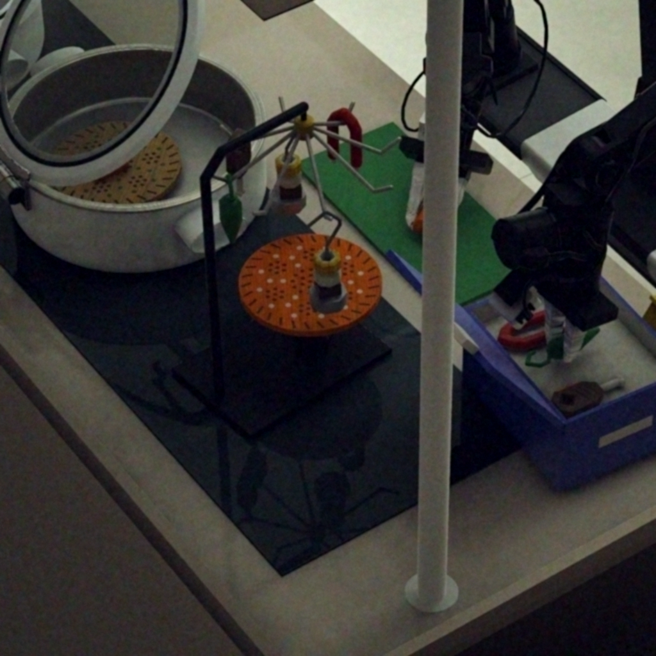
> I'd like the distance from the camera to the black stand seen at [287, 375].
approx. 2.87 m
> What depth would a depth sensor at the camera report for the spot at pixel [122, 481]?
approx. 2.73 m
> Which one is closer to the lens, the spot at pixel [364, 132] or the spot at pixel [637, 401], in this image?
the spot at pixel [637, 401]
> which of the spot at pixel [621, 129] and the spot at pixel [132, 297] does the camera see from farther away
the spot at pixel [132, 297]
> Find the real distance, not the image one, between the spot at pixel [132, 297] and the spot at pixel [637, 401].
approx. 0.64 m
> How far into the scene is the spot at pixel [122, 230], counting from the camera?
approx. 2.95 m
> Does the spot at pixel [448, 639] fall at a range of less than 1 m from the camera? (Y/N)
N
